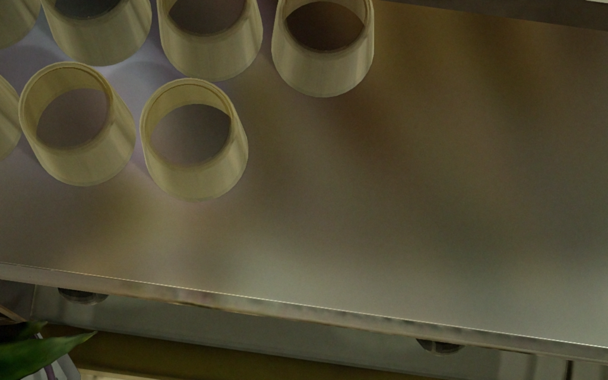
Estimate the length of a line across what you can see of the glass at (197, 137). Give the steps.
Actual size: about 6.3 cm
Opposite edges: (144, 157), (240, 122)
Size in the image = sqrt((240 - 144)^2 + (157 - 122)^2) = 102 px
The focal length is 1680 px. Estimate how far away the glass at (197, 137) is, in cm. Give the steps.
Depth = focal length * actual size / size in the image = 1680 * 6.3 / 102 = 103.8 cm
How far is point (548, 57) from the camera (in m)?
1.079
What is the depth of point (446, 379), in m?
1.456
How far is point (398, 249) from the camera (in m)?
1.058
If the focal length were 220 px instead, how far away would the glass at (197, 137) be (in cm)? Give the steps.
Depth = focal length * actual size / size in the image = 220 * 6.3 / 102 = 13.6 cm
